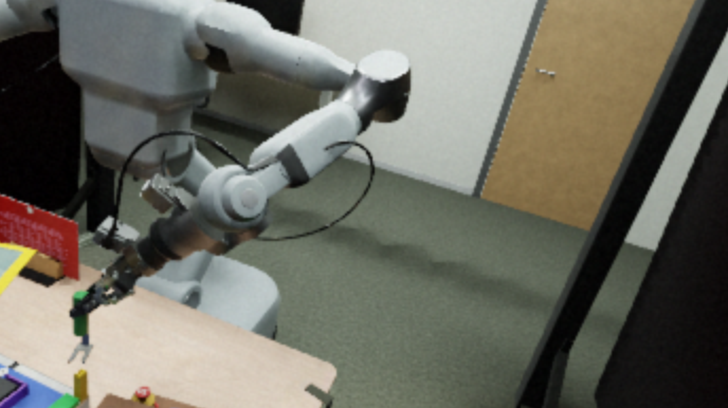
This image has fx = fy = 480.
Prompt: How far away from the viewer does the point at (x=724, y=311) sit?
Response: ~1.07 m

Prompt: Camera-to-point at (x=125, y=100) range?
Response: ~0.97 m

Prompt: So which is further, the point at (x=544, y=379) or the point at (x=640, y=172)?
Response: the point at (x=544, y=379)

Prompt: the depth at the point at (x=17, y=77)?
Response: ~1.67 m

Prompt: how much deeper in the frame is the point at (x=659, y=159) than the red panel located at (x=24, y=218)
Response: ~0.38 m

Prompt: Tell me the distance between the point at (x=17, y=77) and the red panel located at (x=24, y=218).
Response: ~1.02 m

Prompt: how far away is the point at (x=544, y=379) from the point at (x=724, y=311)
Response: ~0.73 m

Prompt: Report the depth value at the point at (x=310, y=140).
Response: ~0.70 m

